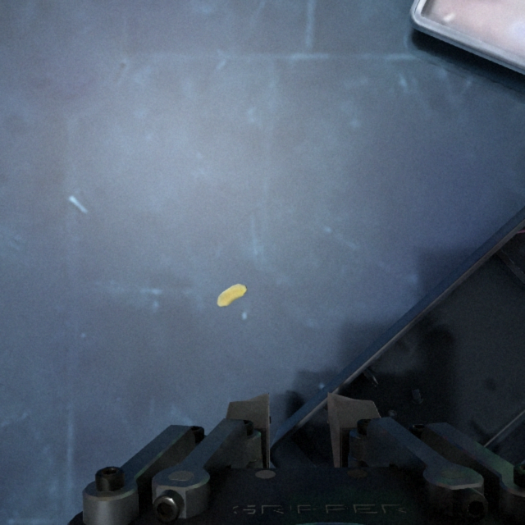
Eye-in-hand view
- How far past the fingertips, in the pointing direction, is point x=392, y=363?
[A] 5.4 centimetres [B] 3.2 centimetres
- [A]
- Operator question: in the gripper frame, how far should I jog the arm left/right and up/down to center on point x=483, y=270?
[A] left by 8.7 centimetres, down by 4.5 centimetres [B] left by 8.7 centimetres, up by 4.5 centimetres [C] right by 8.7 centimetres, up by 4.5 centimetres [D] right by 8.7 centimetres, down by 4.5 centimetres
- [C]
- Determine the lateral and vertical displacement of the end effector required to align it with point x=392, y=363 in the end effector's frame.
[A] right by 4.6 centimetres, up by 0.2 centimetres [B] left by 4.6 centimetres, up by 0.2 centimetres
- [A]
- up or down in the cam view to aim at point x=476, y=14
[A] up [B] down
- [A]
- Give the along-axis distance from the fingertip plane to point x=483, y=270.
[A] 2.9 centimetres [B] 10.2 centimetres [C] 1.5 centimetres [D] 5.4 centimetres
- [D]
